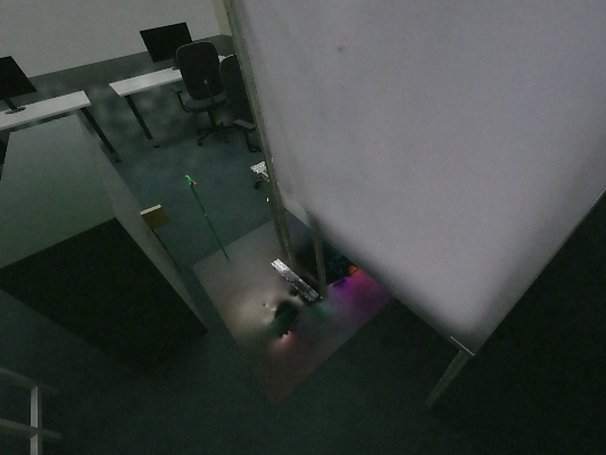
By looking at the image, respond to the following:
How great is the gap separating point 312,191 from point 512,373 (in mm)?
1357

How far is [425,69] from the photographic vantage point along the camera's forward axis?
49.1cm

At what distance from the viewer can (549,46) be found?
34.4 centimetres

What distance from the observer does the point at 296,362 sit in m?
1.487

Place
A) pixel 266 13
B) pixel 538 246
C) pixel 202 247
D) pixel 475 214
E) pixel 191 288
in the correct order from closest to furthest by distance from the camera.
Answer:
1. pixel 538 246
2. pixel 475 214
3. pixel 266 13
4. pixel 191 288
5. pixel 202 247

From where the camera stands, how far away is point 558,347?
1.359 meters

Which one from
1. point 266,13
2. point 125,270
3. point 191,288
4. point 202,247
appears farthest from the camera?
point 202,247

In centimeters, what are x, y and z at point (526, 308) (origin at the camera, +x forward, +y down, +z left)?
(152.4, 47.7, -131.8)

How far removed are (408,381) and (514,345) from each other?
618 millimetres

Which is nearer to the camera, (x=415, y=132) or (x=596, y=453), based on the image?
(x=415, y=132)

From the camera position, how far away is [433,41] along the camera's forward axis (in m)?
0.456

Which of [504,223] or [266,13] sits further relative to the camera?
[266,13]

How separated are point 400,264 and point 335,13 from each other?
69.4cm

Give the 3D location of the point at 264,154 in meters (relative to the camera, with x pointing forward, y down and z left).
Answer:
(1.234, -0.336, 0.174)

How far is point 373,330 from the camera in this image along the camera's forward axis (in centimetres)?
155.6

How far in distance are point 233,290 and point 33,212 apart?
3.596 ft

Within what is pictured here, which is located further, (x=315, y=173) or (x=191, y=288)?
(x=191, y=288)

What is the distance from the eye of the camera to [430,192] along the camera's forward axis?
0.620 meters

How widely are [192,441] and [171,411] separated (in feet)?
0.660

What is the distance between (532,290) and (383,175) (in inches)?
62.10

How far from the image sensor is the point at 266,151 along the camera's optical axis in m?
1.239

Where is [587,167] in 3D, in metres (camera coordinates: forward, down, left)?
(0.372, -0.086, -0.412)

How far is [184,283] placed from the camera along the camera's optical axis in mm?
1988
